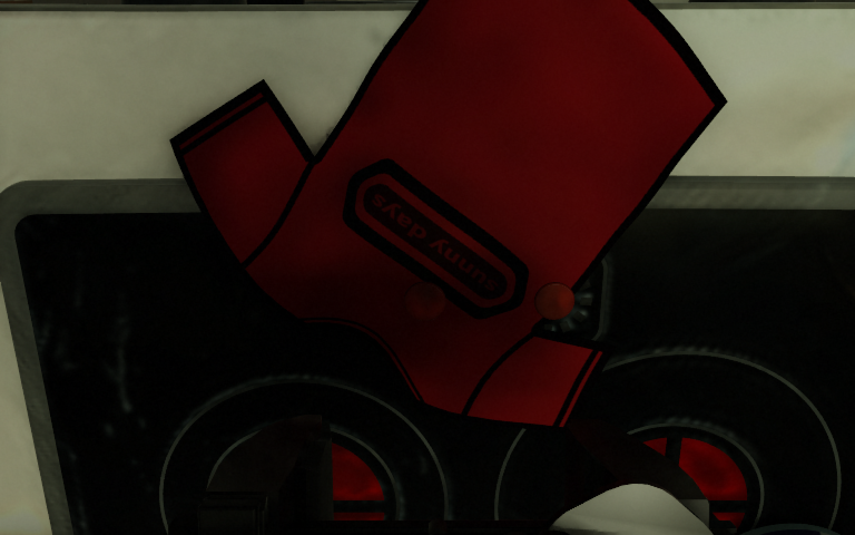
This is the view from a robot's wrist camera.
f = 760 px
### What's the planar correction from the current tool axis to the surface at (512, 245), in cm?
right by 1.9 and up by 5.0

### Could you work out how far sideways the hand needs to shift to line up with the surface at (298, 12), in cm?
left by 3.7

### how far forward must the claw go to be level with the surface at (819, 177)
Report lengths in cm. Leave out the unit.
3.8

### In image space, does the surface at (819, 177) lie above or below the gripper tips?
above

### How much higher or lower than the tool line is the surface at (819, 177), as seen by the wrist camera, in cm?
up by 6.8

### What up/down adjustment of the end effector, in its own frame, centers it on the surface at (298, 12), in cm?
up by 11.0

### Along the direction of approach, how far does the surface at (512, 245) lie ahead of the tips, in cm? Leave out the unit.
3.8

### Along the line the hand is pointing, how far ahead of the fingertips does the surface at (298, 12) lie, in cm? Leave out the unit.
2.8

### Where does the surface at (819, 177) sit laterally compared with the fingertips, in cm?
right by 10.2

